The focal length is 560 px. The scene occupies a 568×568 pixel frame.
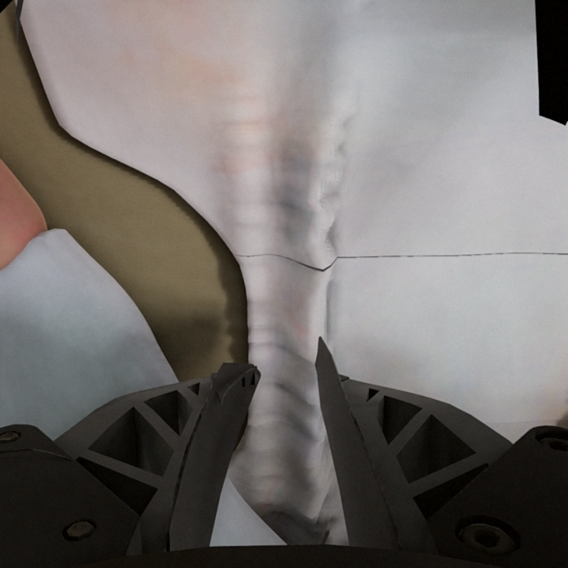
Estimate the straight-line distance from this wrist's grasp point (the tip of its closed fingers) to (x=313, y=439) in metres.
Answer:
0.05

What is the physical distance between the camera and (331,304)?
165 mm

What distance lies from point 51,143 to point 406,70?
0.10 m

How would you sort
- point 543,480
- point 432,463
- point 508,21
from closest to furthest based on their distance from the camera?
point 543,480
point 432,463
point 508,21

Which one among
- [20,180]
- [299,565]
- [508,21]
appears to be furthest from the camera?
[20,180]

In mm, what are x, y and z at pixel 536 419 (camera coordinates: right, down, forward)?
(82, 44, 184)

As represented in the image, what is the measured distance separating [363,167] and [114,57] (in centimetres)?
6.8

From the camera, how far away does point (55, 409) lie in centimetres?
13.7

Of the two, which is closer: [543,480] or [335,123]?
[543,480]

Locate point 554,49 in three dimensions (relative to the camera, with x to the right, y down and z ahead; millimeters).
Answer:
(8, -7, 16)

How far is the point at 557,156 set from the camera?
0.14 m

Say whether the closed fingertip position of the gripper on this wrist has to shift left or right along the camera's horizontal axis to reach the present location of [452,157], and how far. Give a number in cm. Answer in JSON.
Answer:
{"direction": "right", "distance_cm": 4.3}

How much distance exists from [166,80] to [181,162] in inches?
0.84

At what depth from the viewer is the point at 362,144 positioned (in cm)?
14.4

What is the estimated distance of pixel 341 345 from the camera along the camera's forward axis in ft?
0.56

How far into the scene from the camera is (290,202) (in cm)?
14.9

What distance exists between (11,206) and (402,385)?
0.400ft

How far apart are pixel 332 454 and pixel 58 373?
0.228 ft

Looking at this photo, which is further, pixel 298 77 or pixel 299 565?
pixel 298 77

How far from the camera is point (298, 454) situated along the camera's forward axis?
0.595 feet

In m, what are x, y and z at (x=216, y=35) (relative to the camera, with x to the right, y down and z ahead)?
(-0.017, -0.062, 0.139)

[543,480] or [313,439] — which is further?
[313,439]

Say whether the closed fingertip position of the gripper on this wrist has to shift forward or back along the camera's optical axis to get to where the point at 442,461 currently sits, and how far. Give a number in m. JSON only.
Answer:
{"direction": "back", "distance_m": 0.048}

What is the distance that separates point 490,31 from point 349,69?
0.03 meters

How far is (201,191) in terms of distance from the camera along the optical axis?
156 millimetres

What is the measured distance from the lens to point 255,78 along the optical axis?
14.2 centimetres

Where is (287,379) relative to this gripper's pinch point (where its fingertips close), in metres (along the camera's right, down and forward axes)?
(0.001, 0.009, 0.033)
